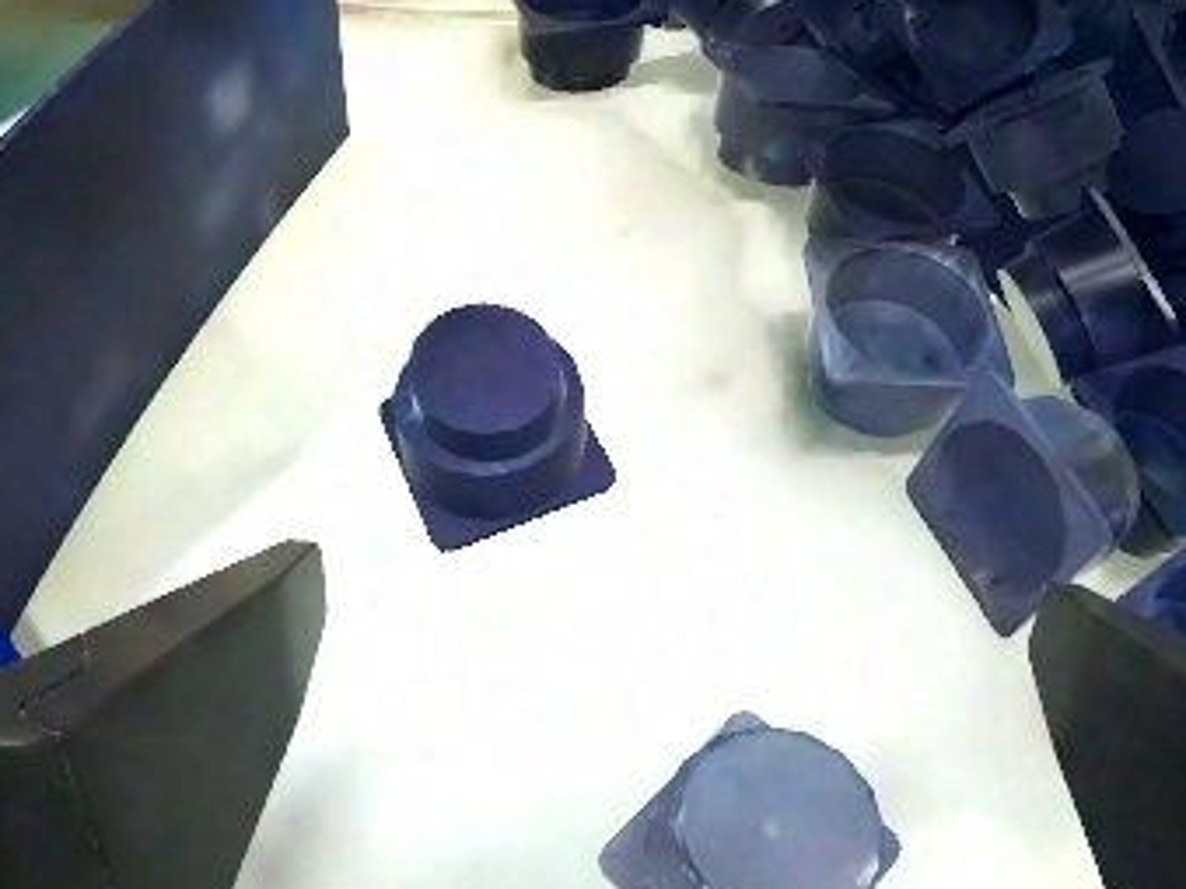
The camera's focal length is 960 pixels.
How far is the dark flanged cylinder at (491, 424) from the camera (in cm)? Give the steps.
Physical size ≈ 4.7 cm
Edges: (447, 311), (529, 521)
Apparent size = √((529 − 447)² + (521 − 311)²) = 225 px
Distance = focal length × physical size ÷ apparent size = 960 × 4.7 ÷ 225 = 20.1 cm
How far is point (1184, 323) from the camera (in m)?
0.21
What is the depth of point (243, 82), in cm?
20.3
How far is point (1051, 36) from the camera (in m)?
0.22
